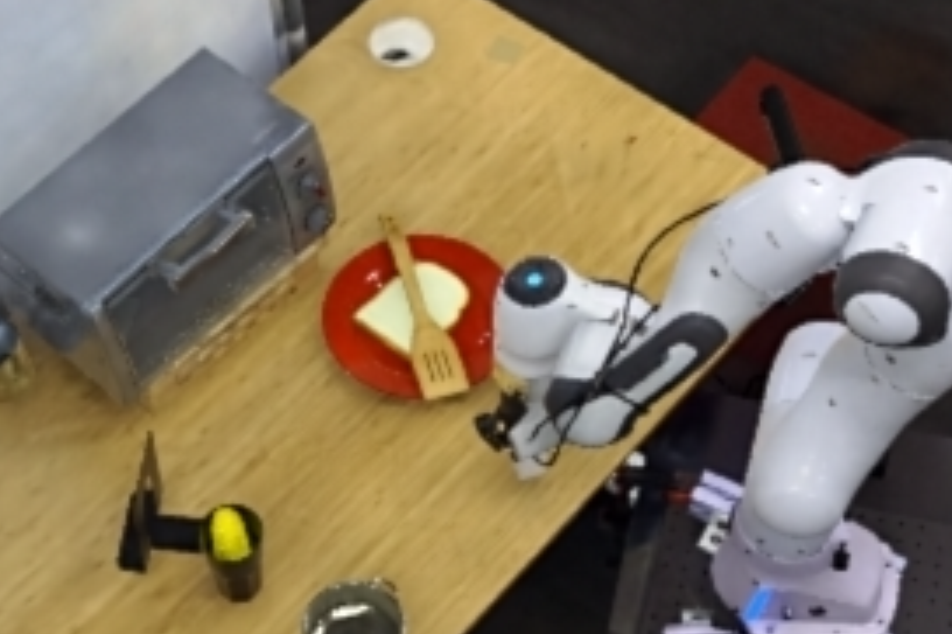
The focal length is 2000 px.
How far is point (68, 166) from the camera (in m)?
2.466
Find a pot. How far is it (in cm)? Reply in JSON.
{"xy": [330, 628], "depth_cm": 241.2}
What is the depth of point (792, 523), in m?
2.098
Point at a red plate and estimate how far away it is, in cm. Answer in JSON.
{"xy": [365, 274], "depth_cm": 265.0}
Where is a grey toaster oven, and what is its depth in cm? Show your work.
Pixel: (183, 201)
Opposite edges: (38, 333), (291, 108)
Apparent size = sqrt((291 - 38)**2 + (333 - 108)**2) = 339 px
True size ~ 42.1 cm
Depth = focal length * true size / apparent size = 2000 * 42.1 / 339 = 248.4 cm
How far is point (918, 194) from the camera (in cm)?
184.6
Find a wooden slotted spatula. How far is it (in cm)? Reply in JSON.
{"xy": [425, 355], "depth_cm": 257.3}
